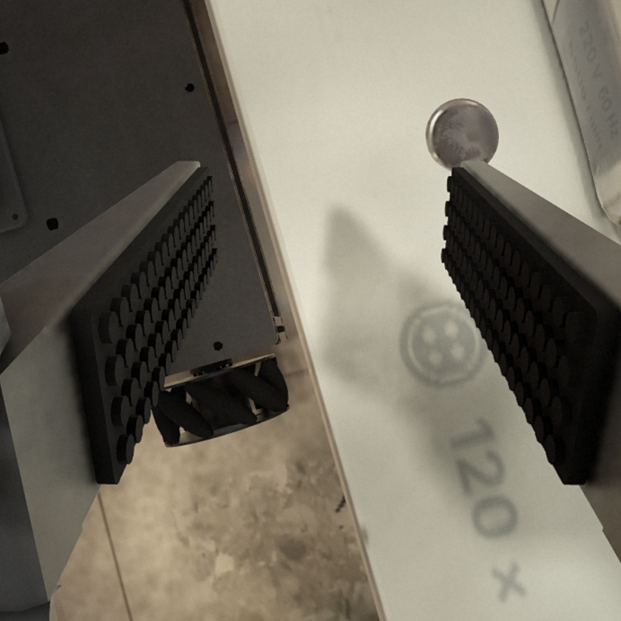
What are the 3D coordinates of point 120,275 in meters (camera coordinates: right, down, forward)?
(-0.020, -0.004, 0.070)

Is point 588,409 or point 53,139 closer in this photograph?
point 588,409

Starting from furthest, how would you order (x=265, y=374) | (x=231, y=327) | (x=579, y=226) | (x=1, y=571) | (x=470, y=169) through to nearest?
(x=265, y=374), (x=231, y=327), (x=470, y=169), (x=579, y=226), (x=1, y=571)

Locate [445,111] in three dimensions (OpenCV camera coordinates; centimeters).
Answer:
(4.7, -6.9, 22.6)

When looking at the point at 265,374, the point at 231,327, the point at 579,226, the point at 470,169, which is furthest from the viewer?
the point at 265,374

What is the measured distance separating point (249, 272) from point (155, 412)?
0.286 m

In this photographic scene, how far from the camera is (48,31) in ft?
2.216

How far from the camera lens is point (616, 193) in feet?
0.673

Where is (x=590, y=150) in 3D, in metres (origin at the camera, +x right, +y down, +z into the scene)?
(0.092, -0.053, 0.215)

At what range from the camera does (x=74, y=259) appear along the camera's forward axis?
0.072 m

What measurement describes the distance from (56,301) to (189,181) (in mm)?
57

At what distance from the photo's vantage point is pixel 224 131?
80.4cm

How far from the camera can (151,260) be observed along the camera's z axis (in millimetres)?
81

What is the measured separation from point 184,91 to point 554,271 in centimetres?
65.6

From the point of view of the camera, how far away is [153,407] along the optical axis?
2.806 ft

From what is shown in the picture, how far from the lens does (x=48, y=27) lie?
2.216 feet

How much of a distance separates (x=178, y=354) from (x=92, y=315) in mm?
617

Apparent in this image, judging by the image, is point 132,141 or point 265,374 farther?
point 265,374

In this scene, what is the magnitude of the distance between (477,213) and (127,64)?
653 millimetres

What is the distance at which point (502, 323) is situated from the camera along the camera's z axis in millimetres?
88

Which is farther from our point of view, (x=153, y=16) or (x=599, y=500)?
(x=153, y=16)

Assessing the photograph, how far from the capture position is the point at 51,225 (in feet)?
2.202

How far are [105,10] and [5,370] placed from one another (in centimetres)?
72.3
